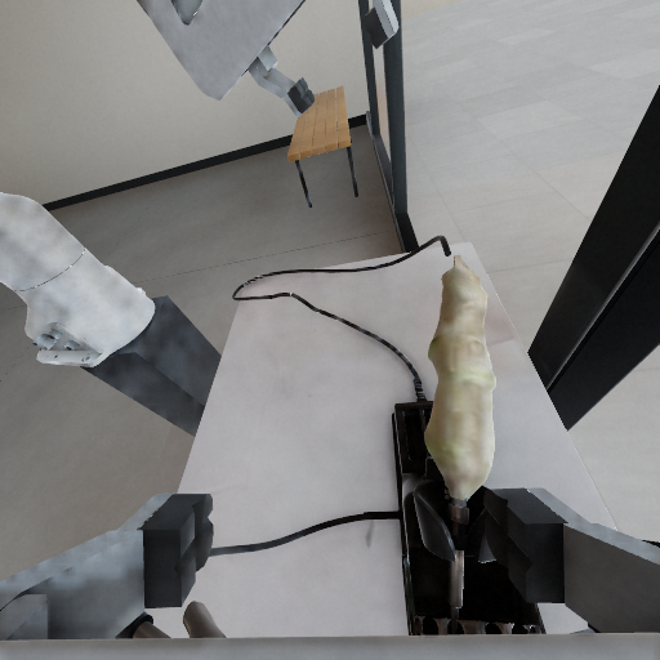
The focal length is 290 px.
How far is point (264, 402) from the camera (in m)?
0.36
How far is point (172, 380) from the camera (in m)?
0.56
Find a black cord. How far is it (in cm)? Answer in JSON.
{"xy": [447, 252], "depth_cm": 24.6}
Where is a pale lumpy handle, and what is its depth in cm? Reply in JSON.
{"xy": [464, 384], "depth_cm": 18.4}
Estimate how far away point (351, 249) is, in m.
1.83
